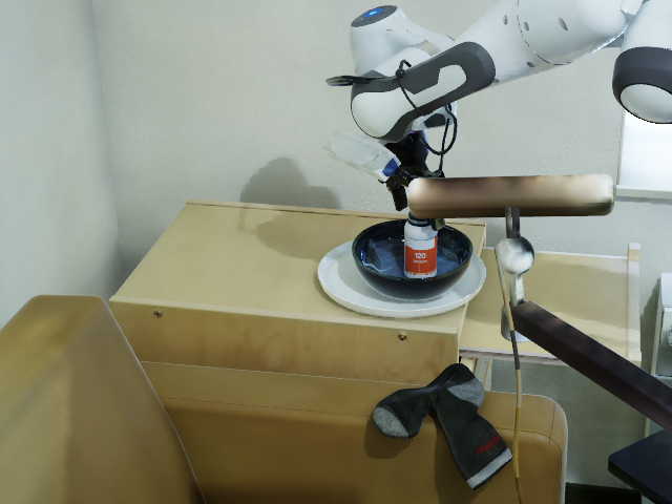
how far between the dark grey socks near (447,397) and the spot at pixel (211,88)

0.86 m.

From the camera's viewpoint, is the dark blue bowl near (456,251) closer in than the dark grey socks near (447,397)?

No.

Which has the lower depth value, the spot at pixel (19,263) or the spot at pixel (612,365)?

The spot at pixel (612,365).

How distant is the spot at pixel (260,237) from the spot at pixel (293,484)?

0.50 m.

